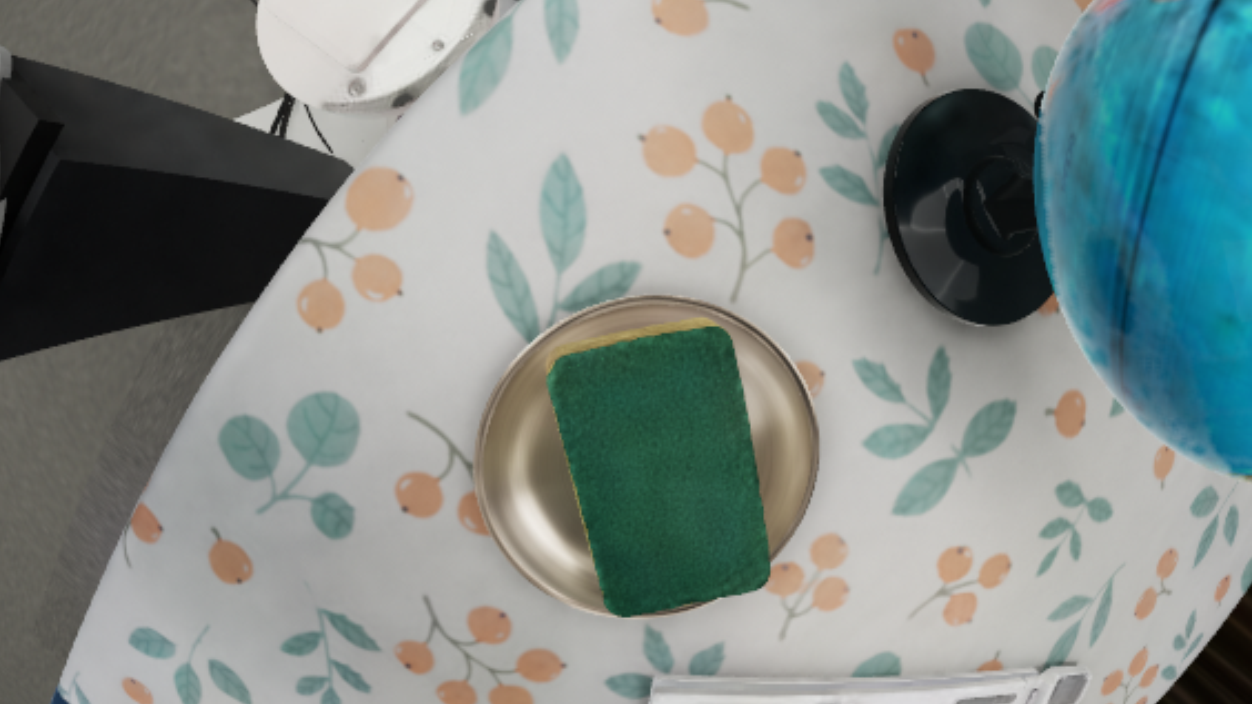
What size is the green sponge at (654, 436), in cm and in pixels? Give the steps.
Real span: about 10.8 cm
Opposite edges: (632, 329), (691, 604)
Span in the image = sqrt((691 - 632)^2 + (604 - 329)^2) = 281 px
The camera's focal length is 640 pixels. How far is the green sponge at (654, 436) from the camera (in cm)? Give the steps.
Depth = focal length * real span / span in the image = 640 * 10.8 / 281 = 24.6 cm
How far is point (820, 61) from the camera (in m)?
0.217
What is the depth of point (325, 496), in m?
0.269
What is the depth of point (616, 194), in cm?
23.4
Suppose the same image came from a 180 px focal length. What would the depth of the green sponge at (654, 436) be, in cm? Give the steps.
Depth = focal length * real span / span in the image = 180 * 10.8 / 281 = 6.9 cm
